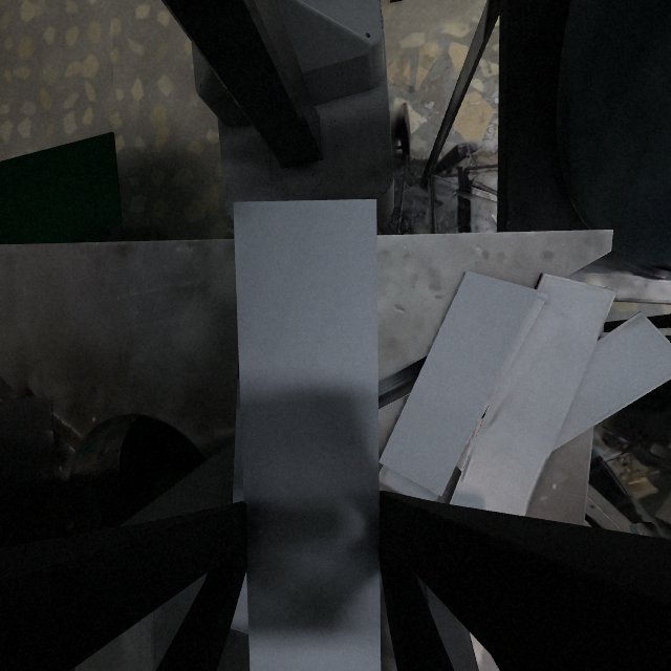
Horizontal and vertical move so the jaws point at the loose grey metal strips at (564, 360), in millimetres? Number only. Use signs: + is left and up.
Answer:
[-178, +45]
Looking down the gripper's axis, how far ahead of the tips is the loose grey metal strips at (564, 360), in millimetres? Number only.
Answer:
123
